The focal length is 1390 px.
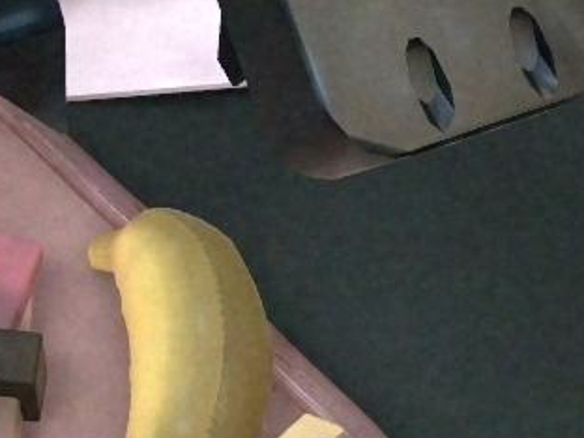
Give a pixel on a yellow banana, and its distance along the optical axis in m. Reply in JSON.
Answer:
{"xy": [176, 270], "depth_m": 0.362}

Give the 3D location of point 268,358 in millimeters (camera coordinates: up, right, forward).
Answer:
(-36, -6, 359)

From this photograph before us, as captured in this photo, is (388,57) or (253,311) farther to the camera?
(253,311)

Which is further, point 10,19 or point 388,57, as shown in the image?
point 10,19

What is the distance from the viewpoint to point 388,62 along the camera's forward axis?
0.604ft

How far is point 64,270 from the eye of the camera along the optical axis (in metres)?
0.402

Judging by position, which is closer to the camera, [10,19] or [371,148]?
[371,148]

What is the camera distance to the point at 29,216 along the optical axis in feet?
1.356

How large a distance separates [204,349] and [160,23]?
16.2cm

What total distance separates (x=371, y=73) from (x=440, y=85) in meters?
0.011

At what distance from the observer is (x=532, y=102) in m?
0.190

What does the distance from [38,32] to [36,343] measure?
0.377 feet

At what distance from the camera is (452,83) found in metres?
0.187

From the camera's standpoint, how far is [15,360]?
14.01 inches

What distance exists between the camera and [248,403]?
347 mm

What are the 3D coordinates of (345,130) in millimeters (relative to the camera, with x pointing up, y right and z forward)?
(12, 7, 181)

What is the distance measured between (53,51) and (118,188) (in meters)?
0.138

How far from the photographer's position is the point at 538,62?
0.194 meters
